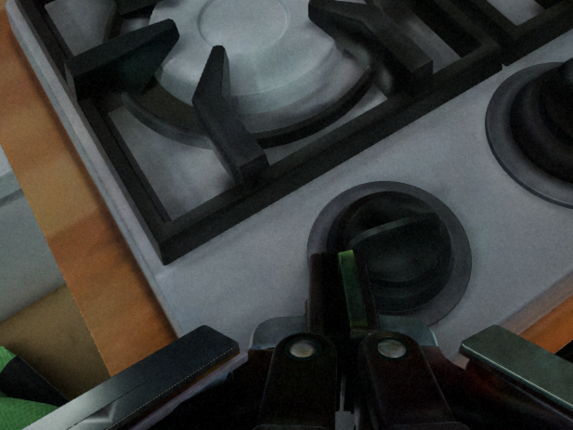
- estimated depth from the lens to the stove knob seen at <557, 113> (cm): 14.6
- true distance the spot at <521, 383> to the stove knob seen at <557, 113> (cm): 10.5
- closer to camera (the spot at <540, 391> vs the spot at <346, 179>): spot at <540, 391>
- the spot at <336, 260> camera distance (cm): 12.3
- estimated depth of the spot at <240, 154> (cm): 14.2
